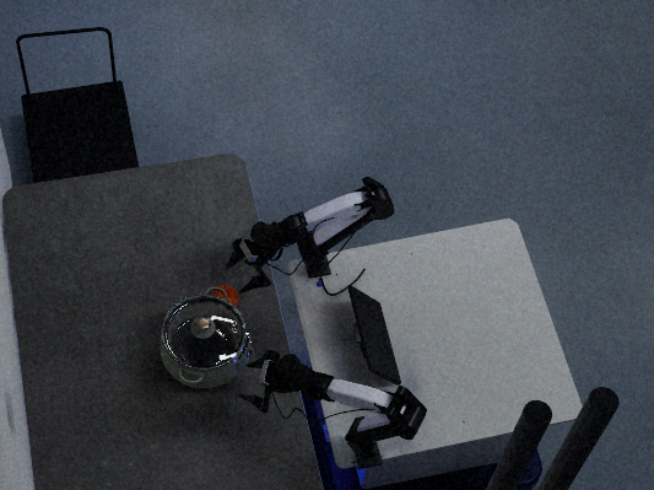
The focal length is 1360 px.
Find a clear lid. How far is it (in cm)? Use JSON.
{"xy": [192, 332], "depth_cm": 375.8}
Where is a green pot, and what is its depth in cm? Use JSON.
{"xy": [225, 370], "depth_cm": 376.7}
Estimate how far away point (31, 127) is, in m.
5.082
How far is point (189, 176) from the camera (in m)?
4.219
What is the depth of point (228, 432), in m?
3.785
